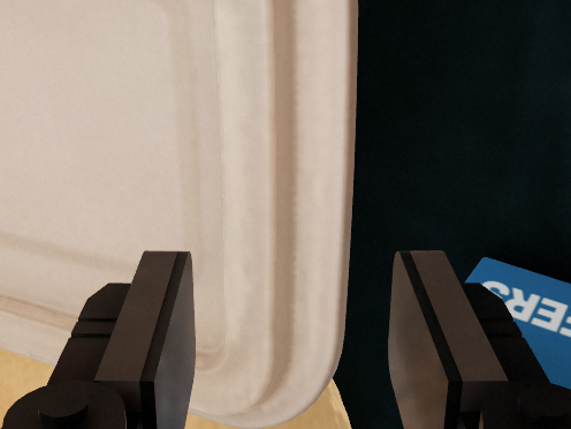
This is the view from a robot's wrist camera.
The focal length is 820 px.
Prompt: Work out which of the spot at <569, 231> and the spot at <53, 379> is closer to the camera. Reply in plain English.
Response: I'd say the spot at <53, 379>.

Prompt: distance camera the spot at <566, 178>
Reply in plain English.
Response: Estimated at 194 mm.

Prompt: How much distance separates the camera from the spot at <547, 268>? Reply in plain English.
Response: Close to 204 mm.

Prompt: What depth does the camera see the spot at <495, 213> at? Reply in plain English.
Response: Roughly 205 mm from the viewpoint.

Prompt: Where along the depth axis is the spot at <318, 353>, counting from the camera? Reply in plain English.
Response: The depth is 177 mm.

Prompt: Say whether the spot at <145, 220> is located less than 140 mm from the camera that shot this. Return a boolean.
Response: false

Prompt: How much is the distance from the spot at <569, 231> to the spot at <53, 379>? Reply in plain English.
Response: Around 140 mm.

